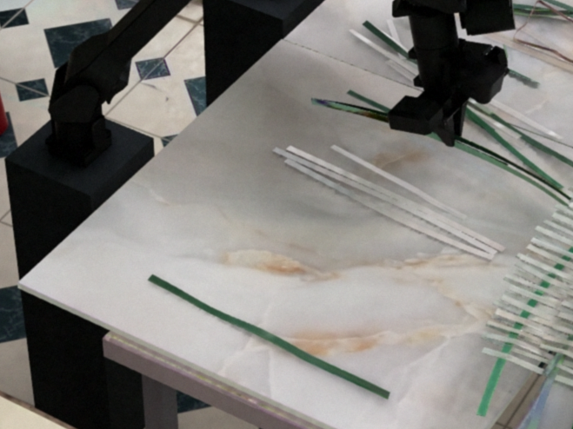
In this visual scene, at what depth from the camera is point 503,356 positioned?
87.32 inches

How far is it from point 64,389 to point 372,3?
711 millimetres

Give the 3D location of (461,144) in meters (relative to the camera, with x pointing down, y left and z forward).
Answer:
(-0.090, -0.226, 2.589)

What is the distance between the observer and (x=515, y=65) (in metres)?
2.793

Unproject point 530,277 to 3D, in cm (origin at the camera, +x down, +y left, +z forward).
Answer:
(7.3, -28.2, 231.2)

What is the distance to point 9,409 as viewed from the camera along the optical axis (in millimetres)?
2376

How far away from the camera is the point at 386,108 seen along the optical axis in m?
2.655

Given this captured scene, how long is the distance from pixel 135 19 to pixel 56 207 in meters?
0.298

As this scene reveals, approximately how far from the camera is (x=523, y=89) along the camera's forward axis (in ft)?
9.031

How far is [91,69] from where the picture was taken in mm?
2531

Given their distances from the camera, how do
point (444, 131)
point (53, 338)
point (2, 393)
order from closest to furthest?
point (2, 393) → point (444, 131) → point (53, 338)

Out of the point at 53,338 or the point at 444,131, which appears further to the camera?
the point at 53,338

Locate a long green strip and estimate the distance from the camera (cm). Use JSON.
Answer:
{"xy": [199, 304], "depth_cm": 242.9}

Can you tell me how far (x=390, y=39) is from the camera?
2.817 metres

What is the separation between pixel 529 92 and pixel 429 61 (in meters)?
0.285

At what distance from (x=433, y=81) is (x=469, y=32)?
8.1cm

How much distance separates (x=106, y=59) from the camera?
2.533 m

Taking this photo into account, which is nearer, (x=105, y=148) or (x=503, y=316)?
(x=503, y=316)
